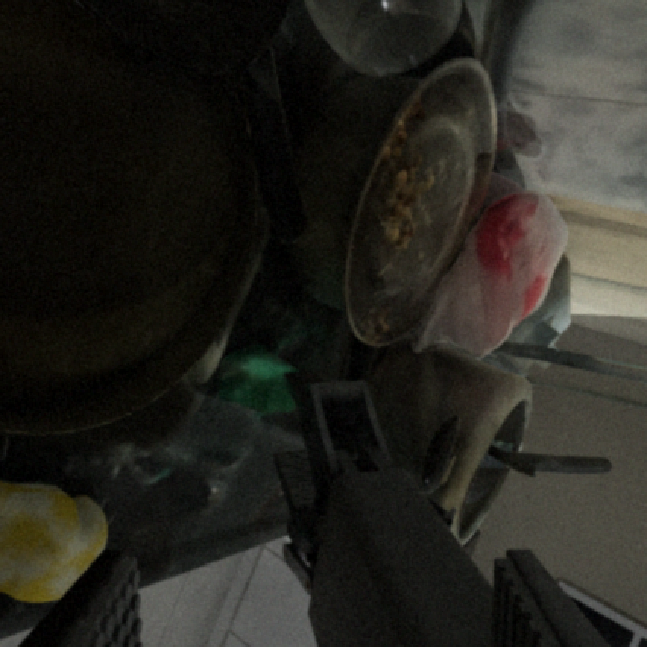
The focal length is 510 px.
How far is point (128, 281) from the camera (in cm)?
25.6
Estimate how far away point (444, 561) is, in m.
0.192
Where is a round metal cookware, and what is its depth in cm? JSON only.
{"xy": [448, 146], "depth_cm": 38.7}
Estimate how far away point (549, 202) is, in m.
0.500
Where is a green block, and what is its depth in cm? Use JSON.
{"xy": [251, 388], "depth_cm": 36.0}
